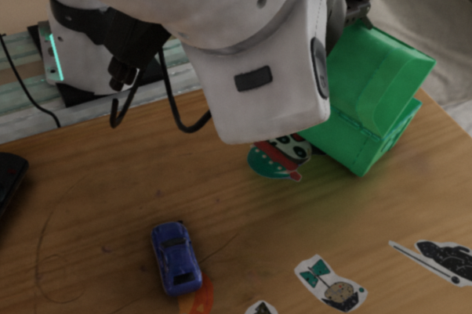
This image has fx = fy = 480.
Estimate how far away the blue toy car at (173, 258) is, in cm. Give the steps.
Actual size ≈ 3.2 cm
Edge pixels: (157, 263), (194, 253)
Apparent size = √((194 − 157)² + (263 − 253)²) = 38 px
Depth = focal length × actual size / apparent size = 480 × 3.2 / 38 = 40.4 cm
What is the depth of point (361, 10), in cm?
37.6
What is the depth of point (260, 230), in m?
0.45
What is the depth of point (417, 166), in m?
0.51
